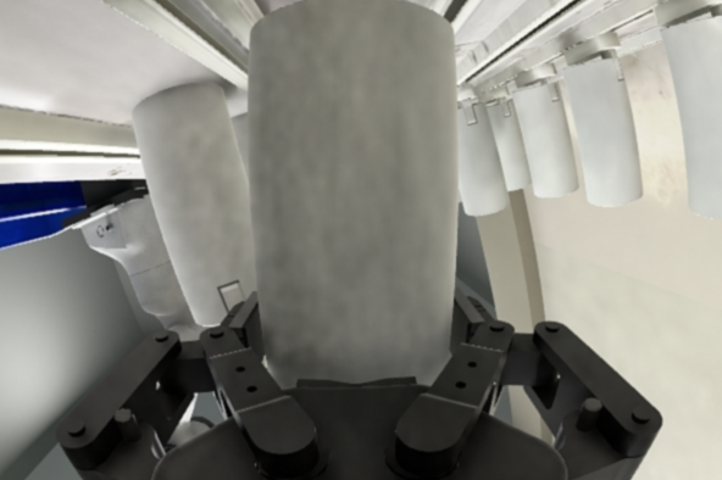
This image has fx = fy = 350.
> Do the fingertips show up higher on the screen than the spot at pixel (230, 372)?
Yes.
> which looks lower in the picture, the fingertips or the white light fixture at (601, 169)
The fingertips.
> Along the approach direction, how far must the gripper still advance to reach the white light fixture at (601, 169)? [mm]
177 mm.
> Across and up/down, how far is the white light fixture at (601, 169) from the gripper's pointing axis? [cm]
27.3 cm to the right, then 5.8 cm up.
